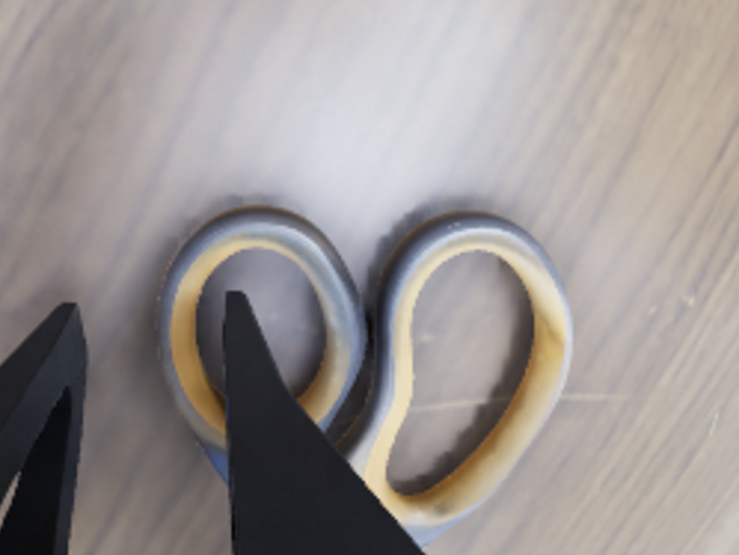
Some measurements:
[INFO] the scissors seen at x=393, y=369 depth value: 145 mm.
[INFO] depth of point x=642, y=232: 161 mm.
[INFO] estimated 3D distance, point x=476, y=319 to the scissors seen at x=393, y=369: 25 mm.
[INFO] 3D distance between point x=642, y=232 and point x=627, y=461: 57 mm.
